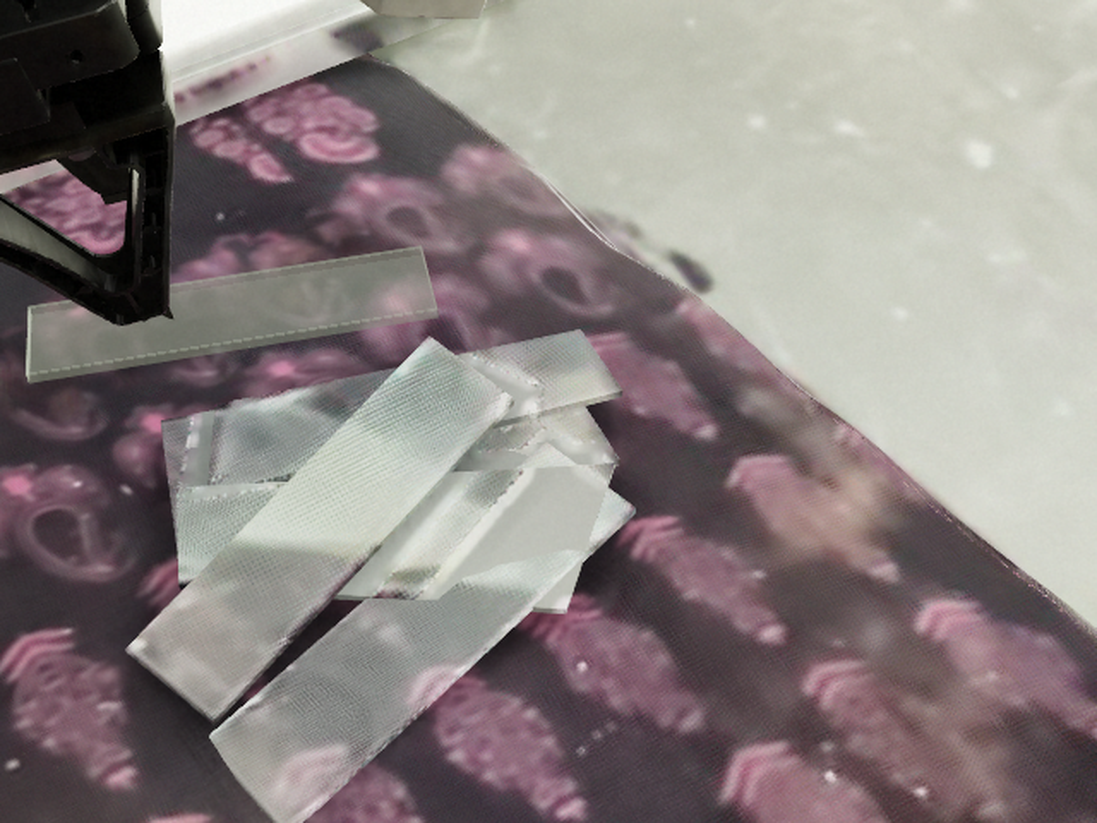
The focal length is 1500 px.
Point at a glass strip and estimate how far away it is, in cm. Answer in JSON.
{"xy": [530, 499], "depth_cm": 34.3}
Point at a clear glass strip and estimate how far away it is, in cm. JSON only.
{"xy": [362, 299], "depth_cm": 39.2}
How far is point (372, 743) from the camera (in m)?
0.31
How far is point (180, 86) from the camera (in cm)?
45.7
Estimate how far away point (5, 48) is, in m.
0.27
